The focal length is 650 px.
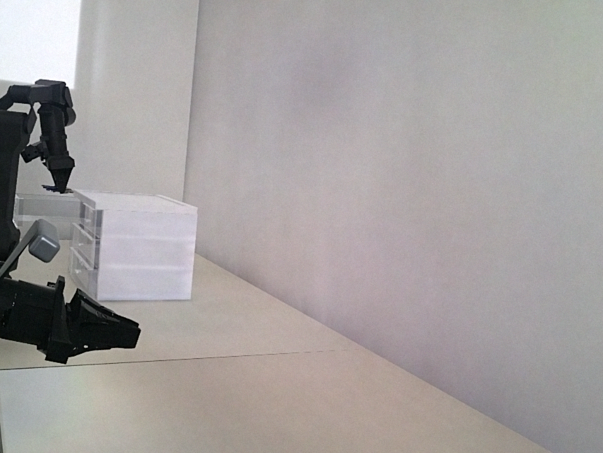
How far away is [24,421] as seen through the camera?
34.21 inches

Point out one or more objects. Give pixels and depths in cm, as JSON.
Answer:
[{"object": "white drawer cabinet", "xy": [121, 245], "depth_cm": 156.7}]

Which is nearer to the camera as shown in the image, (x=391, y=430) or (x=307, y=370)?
(x=391, y=430)

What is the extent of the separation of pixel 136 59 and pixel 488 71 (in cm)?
169.1

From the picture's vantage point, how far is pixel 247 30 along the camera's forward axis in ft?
6.75

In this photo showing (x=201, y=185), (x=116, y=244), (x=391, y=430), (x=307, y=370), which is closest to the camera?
(x=391, y=430)

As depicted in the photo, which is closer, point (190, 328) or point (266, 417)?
point (266, 417)

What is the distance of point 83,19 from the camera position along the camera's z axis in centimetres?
235.5

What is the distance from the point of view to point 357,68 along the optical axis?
145.8 centimetres

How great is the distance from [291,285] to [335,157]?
1.232 ft

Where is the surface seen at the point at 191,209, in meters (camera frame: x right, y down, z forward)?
(-0.273, -0.041, 1.634)

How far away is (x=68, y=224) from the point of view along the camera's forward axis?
7.973 feet

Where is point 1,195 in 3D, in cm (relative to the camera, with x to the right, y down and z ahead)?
(-63.1, -6.6, 138.1)

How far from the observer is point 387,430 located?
0.95 meters

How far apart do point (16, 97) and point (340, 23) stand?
0.74m

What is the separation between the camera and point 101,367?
3.618ft

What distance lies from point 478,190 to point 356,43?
539mm

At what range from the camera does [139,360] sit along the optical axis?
1158 millimetres
